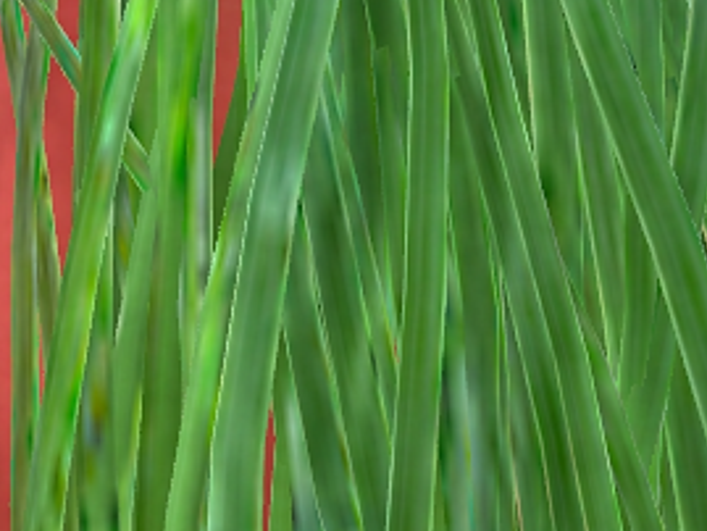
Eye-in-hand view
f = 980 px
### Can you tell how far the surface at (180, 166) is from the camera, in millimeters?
137

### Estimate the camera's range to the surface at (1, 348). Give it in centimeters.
15.2

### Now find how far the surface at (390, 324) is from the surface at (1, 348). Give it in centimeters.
6.2

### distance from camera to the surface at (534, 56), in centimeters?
13.7

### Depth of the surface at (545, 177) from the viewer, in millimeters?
135

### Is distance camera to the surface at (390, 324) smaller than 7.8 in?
yes

